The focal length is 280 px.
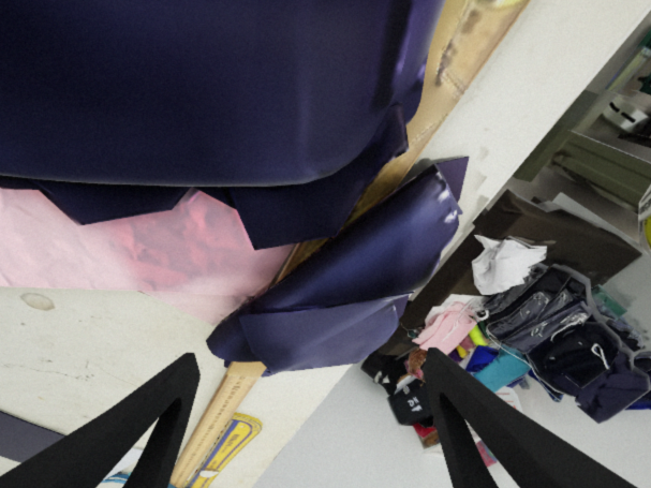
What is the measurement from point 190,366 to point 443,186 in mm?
125

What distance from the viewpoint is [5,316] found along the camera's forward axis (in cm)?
17.8

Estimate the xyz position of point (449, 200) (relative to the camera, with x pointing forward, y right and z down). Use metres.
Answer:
(0.128, 0.057, -0.020)

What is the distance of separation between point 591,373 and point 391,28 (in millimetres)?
1280

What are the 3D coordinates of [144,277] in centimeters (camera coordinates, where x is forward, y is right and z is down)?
(15.8, -10.5, 1.9)

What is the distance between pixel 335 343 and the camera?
0.632ft

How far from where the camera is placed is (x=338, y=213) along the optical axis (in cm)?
13.2

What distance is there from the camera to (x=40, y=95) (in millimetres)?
84

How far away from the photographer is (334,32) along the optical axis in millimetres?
73

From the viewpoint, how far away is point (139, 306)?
0.591 feet

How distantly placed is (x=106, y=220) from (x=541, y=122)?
0.669 ft

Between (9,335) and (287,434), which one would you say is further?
(287,434)

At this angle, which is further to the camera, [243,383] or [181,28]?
[243,383]

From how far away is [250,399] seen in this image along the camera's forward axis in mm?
279

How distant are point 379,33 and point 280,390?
0.943 feet

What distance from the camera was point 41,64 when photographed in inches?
3.06

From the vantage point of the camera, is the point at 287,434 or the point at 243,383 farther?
the point at 287,434
